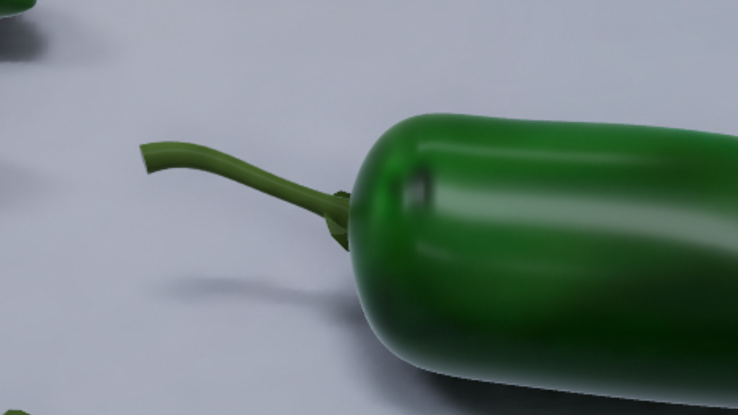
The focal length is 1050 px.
How far back from the lens is the green pepper seen at x=585, y=228, in centimetres? -> Approx. 15.0 centimeters.
At what distance from the camera does the spot at pixel x=395, y=273 appear, in centimetres? -> Approx. 15.5 centimeters.
Length of the straight line joining the spot at pixel x=238, y=171 and the green pepper seen at x=585, y=228, in centimetres? -> Approx. 5.8 centimeters.
What is the distance between the camera and the spot at pixel x=238, y=171, in centimetres? -> Approx. 17.4 centimeters.
How far is the spot at pixel x=719, y=236 from where the picture was taken, in centimetres? -> Approx. 14.8 centimeters.
how far apart the spot at pixel x=550, y=252 and the spot at pixel x=635, y=238
Give it in centimetres. -> Approx. 1.2 centimeters.
How far into the scene is the spot at pixel x=635, y=238, counting from the camera, in centimetres? -> Approx. 14.9 centimeters.
the camera and the spot at pixel x=580, y=149 more than 8 centimeters apart? (yes/no) -> Yes.
